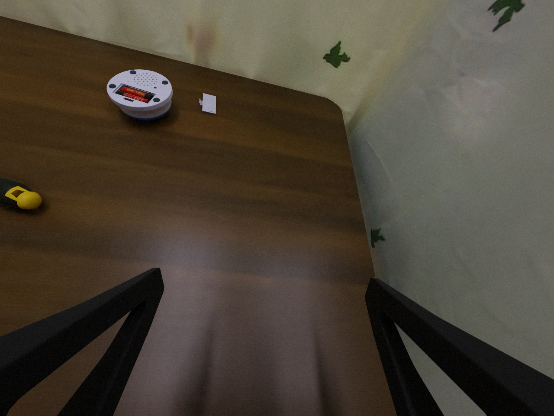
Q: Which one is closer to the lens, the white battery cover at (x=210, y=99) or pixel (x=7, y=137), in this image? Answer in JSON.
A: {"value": "pixel (x=7, y=137)"}
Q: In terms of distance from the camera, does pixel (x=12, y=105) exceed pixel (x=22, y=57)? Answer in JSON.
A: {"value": false}
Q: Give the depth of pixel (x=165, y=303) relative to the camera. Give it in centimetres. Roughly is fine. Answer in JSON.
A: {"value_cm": 23}
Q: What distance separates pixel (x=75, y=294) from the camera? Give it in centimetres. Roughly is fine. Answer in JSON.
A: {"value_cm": 22}
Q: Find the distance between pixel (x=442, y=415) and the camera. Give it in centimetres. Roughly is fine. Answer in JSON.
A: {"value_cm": 8}
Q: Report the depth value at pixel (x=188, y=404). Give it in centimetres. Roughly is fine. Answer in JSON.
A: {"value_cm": 20}
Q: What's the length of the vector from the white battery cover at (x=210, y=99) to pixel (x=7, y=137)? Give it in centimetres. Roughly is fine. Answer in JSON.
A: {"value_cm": 29}
